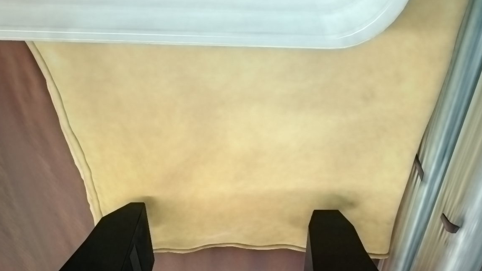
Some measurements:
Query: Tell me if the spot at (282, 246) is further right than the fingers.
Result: Yes
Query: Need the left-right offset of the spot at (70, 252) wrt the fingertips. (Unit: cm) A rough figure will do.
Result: Left by 6 centimetres
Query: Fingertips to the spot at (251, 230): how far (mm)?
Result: About 17 millimetres
